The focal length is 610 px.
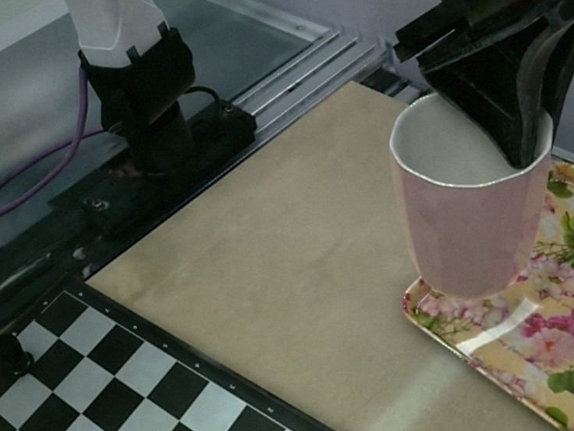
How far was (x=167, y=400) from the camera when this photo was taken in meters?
0.452

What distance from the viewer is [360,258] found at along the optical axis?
1.755 ft

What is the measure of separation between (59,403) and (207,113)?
1.135 feet

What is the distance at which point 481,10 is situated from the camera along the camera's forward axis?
27.4 centimetres

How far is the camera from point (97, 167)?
0.686 m

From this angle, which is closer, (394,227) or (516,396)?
(516,396)

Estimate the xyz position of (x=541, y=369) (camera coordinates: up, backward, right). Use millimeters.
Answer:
(-108, -432, 179)

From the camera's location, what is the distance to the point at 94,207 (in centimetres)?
60.3

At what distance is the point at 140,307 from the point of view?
1.786ft

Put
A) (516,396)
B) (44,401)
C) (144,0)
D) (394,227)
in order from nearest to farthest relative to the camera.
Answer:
(516,396)
(44,401)
(144,0)
(394,227)

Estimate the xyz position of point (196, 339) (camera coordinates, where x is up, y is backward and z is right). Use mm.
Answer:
(-104, -510, -75)

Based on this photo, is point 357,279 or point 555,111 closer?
point 555,111

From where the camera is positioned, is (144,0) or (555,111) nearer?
(555,111)

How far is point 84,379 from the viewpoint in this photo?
0.478 m

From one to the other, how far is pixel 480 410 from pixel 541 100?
0.225 m

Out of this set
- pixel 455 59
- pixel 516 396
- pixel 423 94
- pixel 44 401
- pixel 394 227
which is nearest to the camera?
pixel 455 59

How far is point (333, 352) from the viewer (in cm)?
47.8

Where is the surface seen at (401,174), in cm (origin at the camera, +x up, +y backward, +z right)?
(2.1, -31.9, 5.9)

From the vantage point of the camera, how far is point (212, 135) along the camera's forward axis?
0.654m

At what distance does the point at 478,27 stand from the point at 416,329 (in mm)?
263

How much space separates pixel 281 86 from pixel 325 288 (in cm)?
30.2

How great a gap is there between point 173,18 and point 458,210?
69.5 centimetres

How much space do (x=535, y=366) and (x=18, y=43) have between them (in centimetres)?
85.1
